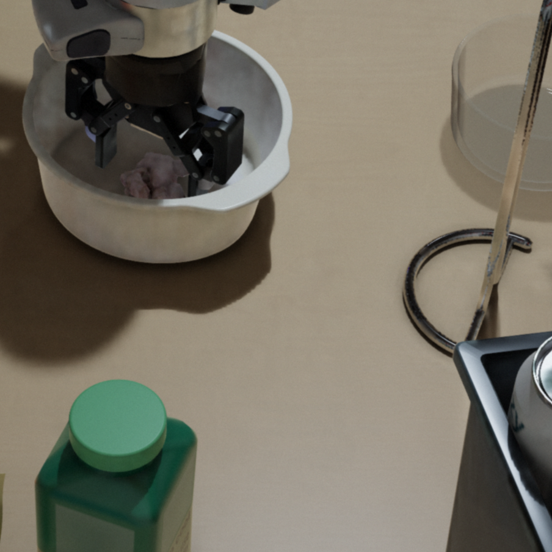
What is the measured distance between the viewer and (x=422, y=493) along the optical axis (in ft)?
4.194

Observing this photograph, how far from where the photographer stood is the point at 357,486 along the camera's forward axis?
1279mm

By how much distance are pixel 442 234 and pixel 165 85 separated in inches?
10.87

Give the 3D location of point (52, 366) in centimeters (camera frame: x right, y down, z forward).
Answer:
(-16.6, 6.7, 133.3)

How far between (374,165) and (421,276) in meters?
0.124

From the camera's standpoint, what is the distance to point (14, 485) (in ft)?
4.138

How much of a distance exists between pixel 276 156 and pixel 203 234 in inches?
3.22

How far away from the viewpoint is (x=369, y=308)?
54.70 inches

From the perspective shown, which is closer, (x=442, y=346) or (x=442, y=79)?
(x=442, y=346)

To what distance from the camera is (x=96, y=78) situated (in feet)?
4.508

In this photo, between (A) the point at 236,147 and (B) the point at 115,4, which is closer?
(B) the point at 115,4

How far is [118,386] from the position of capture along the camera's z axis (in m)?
1.080

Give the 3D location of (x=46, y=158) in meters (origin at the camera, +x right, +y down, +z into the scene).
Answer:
(-0.173, -0.088, 1.355)

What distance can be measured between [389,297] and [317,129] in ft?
0.626

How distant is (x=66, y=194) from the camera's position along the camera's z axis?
4.500 ft

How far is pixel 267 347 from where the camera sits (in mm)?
1358

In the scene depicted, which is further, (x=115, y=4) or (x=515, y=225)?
(x=515, y=225)

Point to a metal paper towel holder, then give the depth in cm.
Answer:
[512, 176], 127.6 cm
